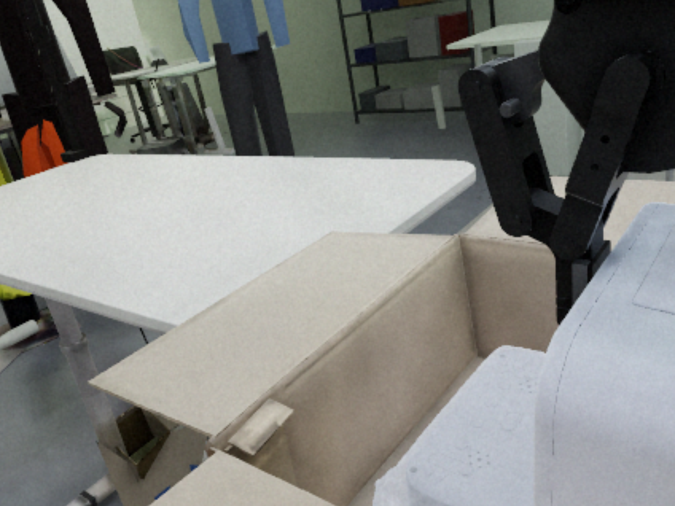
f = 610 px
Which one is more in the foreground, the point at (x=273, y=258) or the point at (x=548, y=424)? The point at (x=548, y=424).
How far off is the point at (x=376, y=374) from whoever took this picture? About 38.9 centimetres.
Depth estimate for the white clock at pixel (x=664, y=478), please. About 15.3 centimetres.
